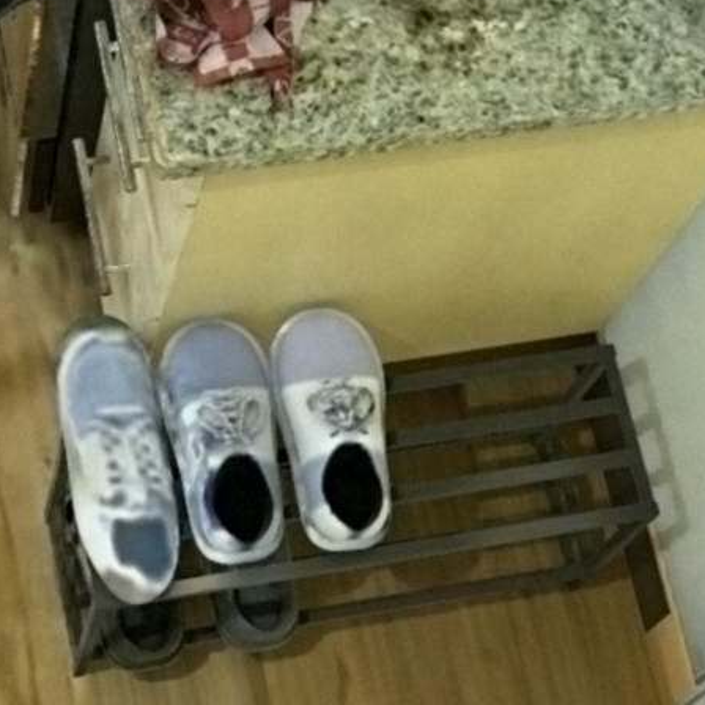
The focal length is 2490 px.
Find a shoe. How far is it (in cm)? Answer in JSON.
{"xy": [107, 409], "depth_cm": 258.7}
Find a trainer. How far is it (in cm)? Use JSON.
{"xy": [222, 477], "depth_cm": 256.8}
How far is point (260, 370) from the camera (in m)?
2.628
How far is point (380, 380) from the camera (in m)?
2.653
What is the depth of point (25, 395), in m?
2.971
